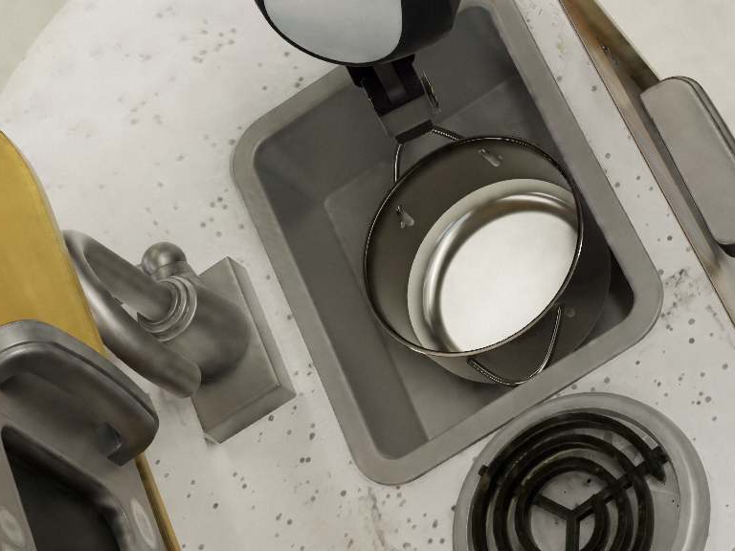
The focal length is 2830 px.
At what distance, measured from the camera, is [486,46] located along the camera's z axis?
158.5 cm

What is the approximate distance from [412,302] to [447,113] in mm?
120

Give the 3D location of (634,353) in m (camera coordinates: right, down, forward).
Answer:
(0.135, 0.039, 1.425)

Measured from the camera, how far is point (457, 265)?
1.57 m

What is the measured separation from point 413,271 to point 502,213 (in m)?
0.06

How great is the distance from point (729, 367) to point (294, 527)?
0.25m

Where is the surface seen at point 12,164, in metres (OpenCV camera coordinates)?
(-0.167, -0.053, 1.333)

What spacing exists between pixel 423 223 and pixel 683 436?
0.24m

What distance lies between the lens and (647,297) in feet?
4.70

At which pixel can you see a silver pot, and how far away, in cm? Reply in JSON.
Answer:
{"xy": [499, 256], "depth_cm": 156.3}

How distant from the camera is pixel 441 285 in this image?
5.159 feet

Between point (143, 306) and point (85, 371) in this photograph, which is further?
point (143, 306)

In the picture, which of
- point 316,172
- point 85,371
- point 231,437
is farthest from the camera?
point 316,172

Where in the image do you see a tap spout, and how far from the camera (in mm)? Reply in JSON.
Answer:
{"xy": [100, 260], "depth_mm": 1418}

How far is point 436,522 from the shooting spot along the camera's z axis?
143.9 cm

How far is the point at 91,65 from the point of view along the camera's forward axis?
167.0 centimetres

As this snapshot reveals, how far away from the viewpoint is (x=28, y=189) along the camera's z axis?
1322 millimetres

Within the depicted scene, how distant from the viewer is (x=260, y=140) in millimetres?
1586

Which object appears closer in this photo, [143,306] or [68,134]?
[143,306]
